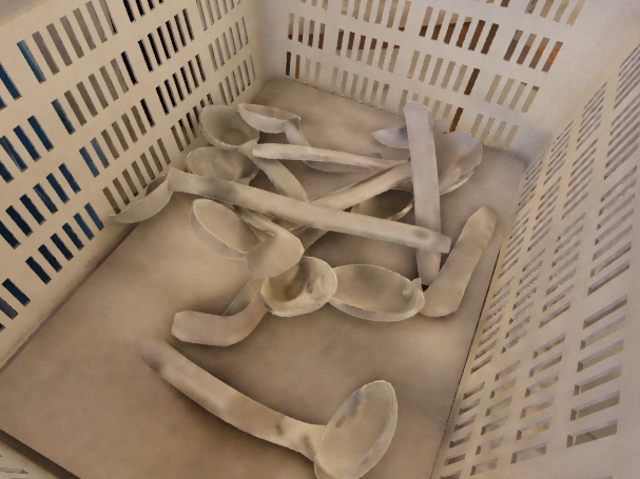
The vector from the white ladle located at (x=426, y=179) to the point at (x=116, y=298) has a length of 0.292 m.
Measured point to point, the point at (x=477, y=313) and the point at (x=605, y=274) are 0.162 m apart.
The range from the camera to the white ladle located at (x=426, y=179) is 0.437 m.
The distance from the camera to the point at (x=477, y=313) is 0.396 m.
In the depth comparison of the point at (x=179, y=156) and the point at (x=605, y=274), the closer one is the point at (x=605, y=274).
In this image, the depth of the point at (x=469, y=120) is roughly 0.519 m.
